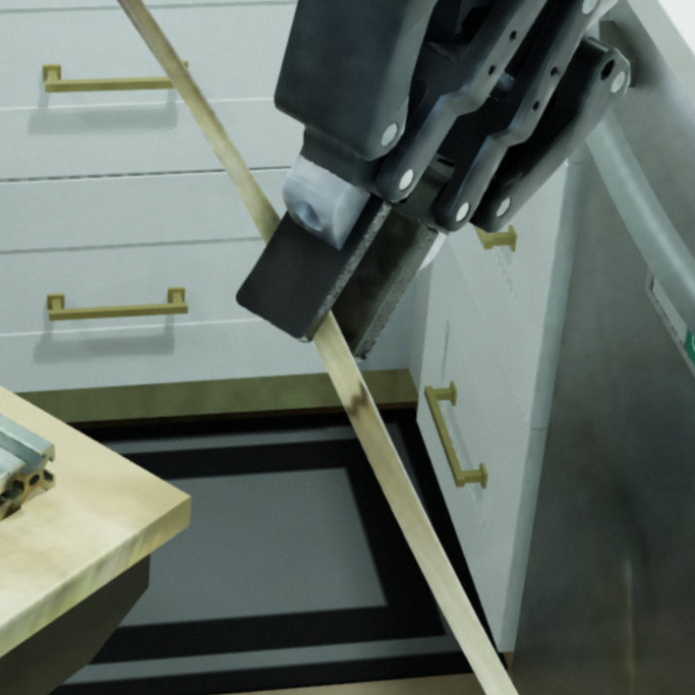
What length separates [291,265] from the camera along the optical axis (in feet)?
1.62

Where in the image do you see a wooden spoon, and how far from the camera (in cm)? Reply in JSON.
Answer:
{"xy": [432, 550], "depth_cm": 47.3}

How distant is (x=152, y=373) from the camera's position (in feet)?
7.87

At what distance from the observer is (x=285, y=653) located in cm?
224.6

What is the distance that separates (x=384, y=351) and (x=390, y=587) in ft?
0.93

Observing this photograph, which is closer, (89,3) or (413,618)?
(89,3)

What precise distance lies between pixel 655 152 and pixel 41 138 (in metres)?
0.81

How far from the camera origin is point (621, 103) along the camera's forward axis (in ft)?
5.46

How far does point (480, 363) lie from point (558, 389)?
0.23 m

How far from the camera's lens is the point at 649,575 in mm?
1665

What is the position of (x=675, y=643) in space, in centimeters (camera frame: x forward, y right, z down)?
(161.5, 24.4, 22.0)

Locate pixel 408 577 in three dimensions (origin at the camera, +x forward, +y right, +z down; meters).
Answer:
(2.356, 0.066, 0.250)

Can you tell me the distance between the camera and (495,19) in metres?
0.48

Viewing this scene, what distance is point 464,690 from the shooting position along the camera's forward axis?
2.23 m

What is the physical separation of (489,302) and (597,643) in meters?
0.38

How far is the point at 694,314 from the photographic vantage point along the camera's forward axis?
136.6cm

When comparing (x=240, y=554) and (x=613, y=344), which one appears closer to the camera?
(x=613, y=344)

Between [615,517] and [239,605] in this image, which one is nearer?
[615,517]
